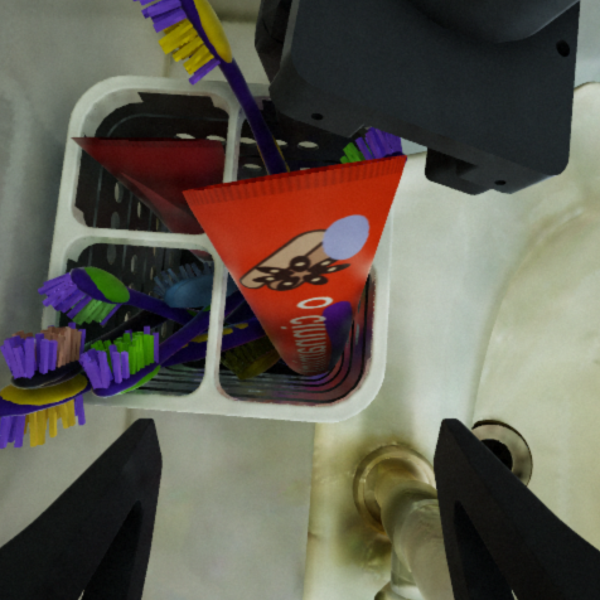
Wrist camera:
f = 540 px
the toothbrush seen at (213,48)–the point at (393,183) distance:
7.4 cm
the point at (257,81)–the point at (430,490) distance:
25.3 cm
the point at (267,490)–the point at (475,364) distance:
15.7 cm
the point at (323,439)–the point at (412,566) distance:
13.4 cm
